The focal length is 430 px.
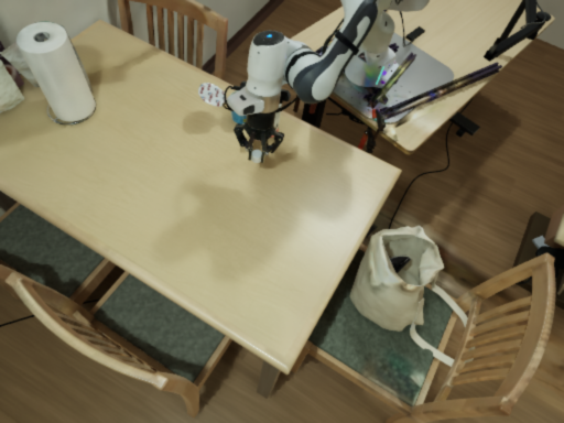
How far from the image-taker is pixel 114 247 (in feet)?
3.914

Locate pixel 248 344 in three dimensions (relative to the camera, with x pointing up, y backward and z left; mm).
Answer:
(-338, -1090, 86)

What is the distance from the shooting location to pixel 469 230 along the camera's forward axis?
2.235 metres

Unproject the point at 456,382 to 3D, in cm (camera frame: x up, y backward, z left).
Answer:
(-50.5, -126.0, -51.5)

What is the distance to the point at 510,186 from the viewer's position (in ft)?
7.910

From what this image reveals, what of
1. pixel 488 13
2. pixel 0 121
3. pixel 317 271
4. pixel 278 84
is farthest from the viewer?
pixel 488 13

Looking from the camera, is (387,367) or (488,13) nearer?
(387,367)

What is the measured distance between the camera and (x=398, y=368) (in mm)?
1423

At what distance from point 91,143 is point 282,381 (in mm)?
1178

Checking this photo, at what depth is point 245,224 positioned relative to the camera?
1.267 meters

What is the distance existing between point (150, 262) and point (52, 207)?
1.132 feet

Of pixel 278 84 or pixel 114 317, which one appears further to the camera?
pixel 114 317

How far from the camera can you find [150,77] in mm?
1544

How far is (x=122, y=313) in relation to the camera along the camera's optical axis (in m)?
1.438

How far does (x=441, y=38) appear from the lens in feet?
6.032

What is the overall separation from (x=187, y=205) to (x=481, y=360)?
3.149 ft

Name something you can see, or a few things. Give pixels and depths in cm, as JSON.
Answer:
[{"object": "chair", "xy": [212, 20], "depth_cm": 163.0}, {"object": "white paper towel roll", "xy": [58, 83], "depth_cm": 125.6}, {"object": "white cloth bag", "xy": [386, 303], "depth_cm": 135.6}]

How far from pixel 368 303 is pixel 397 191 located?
106.5 centimetres
